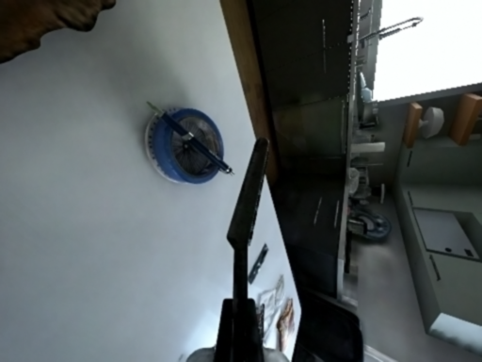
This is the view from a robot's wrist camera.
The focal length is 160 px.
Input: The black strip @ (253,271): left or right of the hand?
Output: right
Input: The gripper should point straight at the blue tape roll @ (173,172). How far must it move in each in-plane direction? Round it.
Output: left 8cm / up 9cm
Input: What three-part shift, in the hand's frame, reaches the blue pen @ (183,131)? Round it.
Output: left 6cm / up 14cm / forward 8cm
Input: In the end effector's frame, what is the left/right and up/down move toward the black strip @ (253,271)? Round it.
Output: right 3cm / down 15cm
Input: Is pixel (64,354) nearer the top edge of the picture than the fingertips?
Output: no
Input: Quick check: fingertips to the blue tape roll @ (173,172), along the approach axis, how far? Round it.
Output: 8cm
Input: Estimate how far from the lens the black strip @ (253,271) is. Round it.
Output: 40cm
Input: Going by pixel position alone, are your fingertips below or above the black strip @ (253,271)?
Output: below
